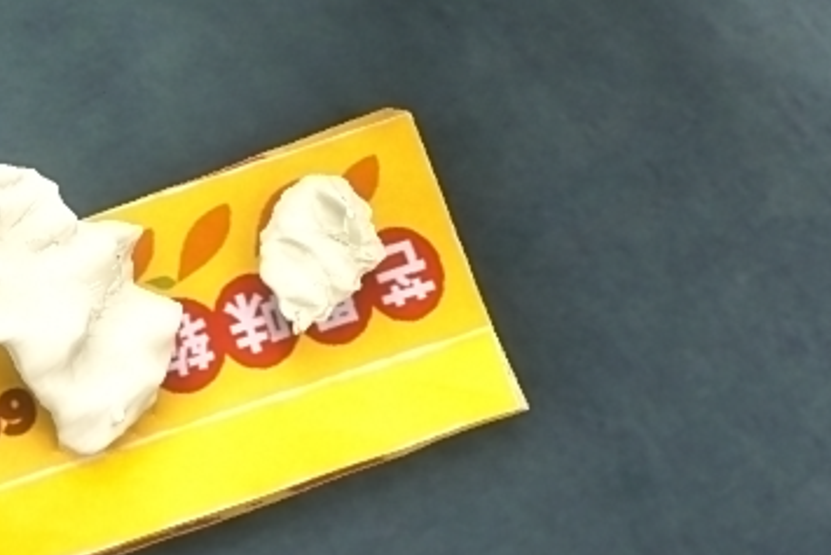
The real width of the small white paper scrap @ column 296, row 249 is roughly 3.0cm.
